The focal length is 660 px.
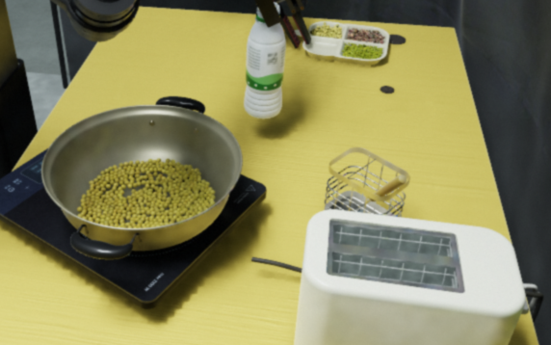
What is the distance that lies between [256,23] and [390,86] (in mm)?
391

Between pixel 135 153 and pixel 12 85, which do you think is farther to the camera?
pixel 12 85

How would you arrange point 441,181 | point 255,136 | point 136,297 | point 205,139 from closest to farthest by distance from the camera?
point 136,297, point 205,139, point 441,181, point 255,136

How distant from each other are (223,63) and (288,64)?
13.4cm

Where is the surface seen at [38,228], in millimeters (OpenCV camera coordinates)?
(-321, 77, 862)

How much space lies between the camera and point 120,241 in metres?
0.792

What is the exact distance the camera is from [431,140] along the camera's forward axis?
1.160m

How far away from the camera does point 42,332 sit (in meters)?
0.792

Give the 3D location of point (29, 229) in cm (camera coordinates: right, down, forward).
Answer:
(-33.2, 7.8, 85.9)

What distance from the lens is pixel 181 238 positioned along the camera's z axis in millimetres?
816

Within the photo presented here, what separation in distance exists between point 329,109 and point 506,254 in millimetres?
553

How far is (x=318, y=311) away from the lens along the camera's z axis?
0.700 meters

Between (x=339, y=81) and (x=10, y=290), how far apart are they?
74.1 centimetres

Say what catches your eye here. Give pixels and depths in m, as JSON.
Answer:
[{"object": "white toaster", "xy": [358, 282], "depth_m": 0.680}, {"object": "metal pot", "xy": [89, 155], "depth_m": 0.943}, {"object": "white divided plate", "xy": [335, 48], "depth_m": 1.392}, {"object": "white milk drink bottle", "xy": [269, 103], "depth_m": 1.066}, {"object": "silver wire utensil holder", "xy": [353, 198], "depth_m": 1.020}]

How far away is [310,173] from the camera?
1069 mm

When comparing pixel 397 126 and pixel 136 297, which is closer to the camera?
pixel 136 297

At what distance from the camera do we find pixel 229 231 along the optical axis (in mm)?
896

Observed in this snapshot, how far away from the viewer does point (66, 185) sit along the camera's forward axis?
897 mm
